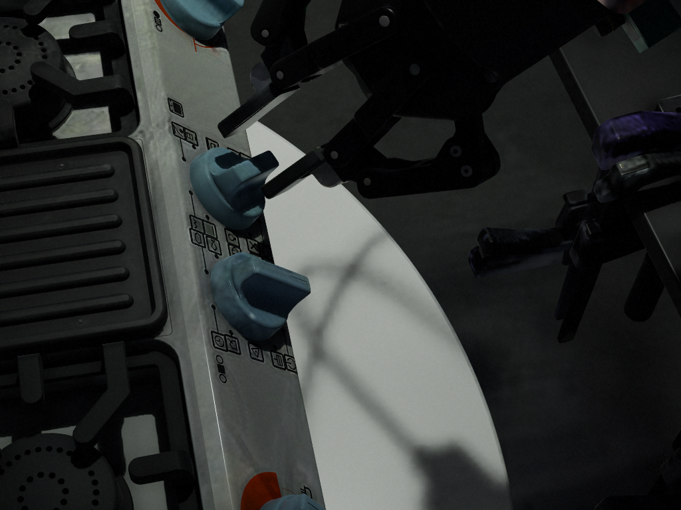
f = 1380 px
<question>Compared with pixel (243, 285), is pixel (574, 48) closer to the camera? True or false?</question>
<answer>False</answer>
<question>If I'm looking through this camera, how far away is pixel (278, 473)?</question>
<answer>Relative to the camera, pixel (278, 473) sits at a depth of 58.2 centimetres.</answer>
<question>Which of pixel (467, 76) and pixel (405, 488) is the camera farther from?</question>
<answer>Ranking pixel (467, 76) and pixel (405, 488) by depth, the farther comes out as pixel (405, 488).</answer>
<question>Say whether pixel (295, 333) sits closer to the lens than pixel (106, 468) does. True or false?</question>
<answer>False</answer>
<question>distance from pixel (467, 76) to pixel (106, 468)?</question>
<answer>Between pixel (467, 76) and pixel (106, 468), the distance is 22.1 centimetres.</answer>
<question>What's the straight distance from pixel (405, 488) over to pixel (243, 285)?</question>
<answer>In the real scene, pixel (405, 488) and pixel (243, 285) are separated by 38.9 centimetres, point to point.</answer>
